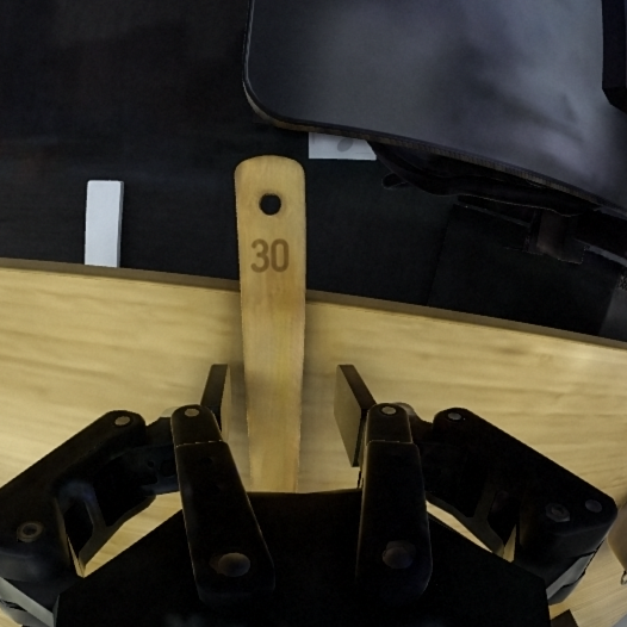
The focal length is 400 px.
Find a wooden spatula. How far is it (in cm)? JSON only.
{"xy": [274, 298], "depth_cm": 13.8}
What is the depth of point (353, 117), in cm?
11.0
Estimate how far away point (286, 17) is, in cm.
9.6
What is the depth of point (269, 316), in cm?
13.9
